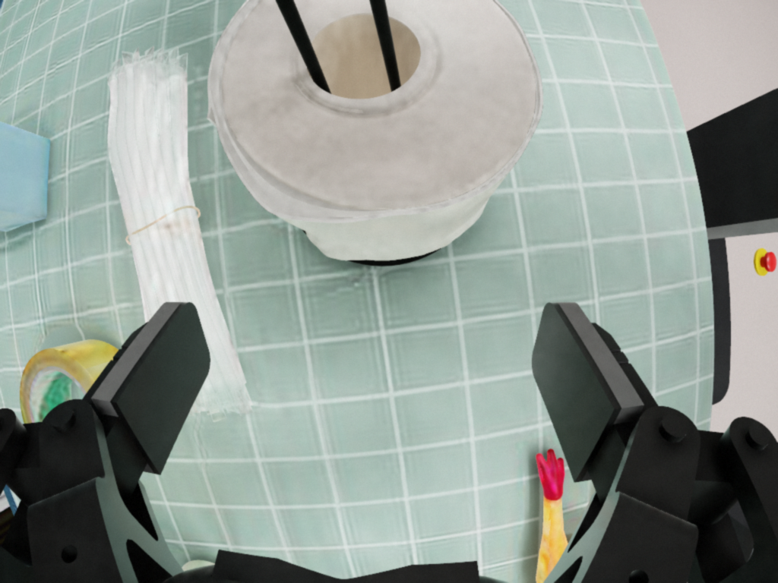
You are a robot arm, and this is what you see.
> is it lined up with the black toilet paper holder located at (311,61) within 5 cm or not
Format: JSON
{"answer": false}
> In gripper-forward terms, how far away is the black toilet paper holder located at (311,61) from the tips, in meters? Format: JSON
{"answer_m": 0.056}
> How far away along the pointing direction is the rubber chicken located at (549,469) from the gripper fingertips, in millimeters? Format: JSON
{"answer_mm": 55}
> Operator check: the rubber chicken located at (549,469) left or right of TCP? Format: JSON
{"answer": "right"}
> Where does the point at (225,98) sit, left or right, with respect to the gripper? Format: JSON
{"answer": "left"}
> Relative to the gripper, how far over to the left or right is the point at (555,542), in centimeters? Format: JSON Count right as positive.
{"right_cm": 11.8}
